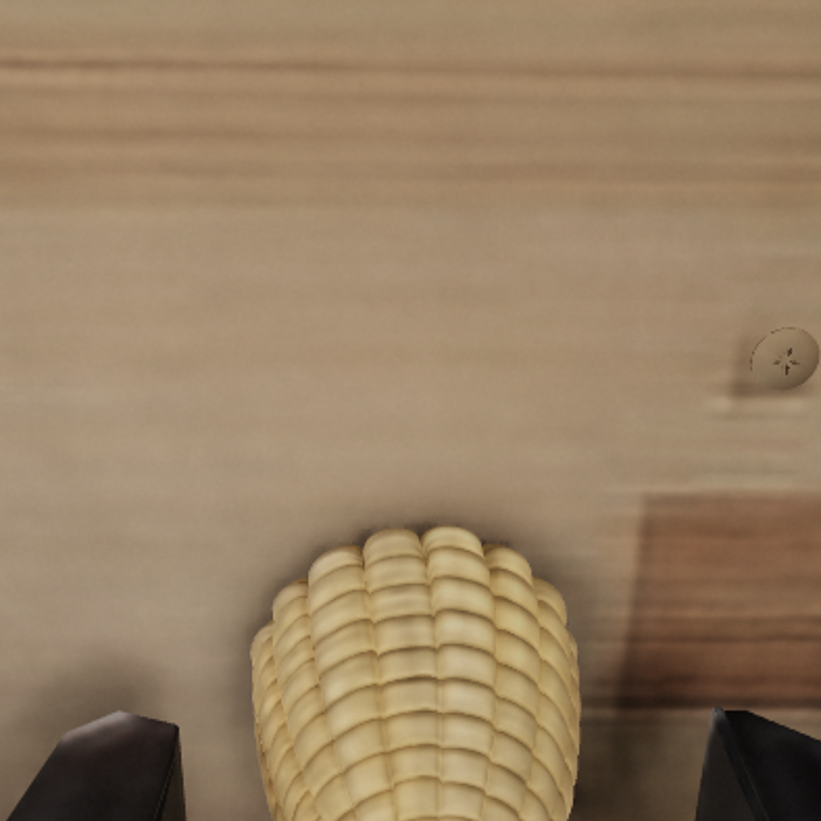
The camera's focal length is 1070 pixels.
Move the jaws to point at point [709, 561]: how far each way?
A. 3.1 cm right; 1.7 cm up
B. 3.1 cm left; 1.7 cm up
A.
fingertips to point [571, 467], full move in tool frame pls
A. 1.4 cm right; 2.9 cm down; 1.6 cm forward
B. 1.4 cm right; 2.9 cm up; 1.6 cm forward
B.
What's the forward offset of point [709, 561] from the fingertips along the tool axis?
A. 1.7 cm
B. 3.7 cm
A.
